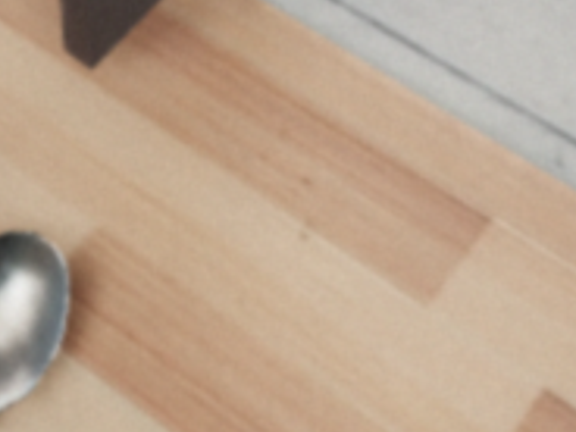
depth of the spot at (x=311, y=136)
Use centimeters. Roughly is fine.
About 26 centimeters.
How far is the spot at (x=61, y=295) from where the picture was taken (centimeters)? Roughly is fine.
Estimated at 22 centimeters.
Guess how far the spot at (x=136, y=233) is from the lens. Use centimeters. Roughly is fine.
Somewhere near 24 centimeters.
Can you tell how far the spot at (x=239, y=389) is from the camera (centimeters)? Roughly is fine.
Estimated at 22 centimeters.
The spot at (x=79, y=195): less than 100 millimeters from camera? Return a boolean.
False
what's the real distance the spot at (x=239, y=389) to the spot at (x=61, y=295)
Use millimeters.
The distance is about 45 millimeters.
